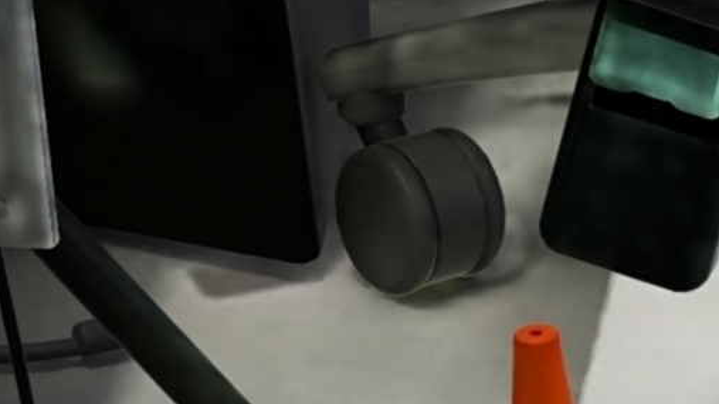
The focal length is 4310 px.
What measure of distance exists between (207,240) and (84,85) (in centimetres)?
9.6

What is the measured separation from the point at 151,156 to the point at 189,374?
0.87 metres

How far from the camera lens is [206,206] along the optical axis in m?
2.10

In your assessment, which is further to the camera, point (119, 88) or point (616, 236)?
point (119, 88)

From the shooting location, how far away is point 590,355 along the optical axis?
0.85 metres

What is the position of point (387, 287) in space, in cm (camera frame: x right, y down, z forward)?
(1.4, 4.1, 206.1)

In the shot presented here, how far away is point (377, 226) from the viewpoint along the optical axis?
2.06 m

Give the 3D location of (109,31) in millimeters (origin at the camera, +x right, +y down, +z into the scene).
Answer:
(-120, -82, 2068)

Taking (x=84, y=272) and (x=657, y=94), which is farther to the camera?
(x=84, y=272)

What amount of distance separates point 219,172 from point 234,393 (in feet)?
2.78

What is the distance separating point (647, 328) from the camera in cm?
86.2

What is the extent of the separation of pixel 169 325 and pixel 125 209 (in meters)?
0.89

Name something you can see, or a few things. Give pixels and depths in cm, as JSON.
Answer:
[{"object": "grey chair", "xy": [438, 204], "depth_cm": 203.7}]

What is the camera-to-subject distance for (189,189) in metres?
2.10

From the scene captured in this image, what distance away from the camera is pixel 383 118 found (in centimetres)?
207.5

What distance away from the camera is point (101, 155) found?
2113 mm

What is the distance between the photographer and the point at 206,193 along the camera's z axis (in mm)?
2093
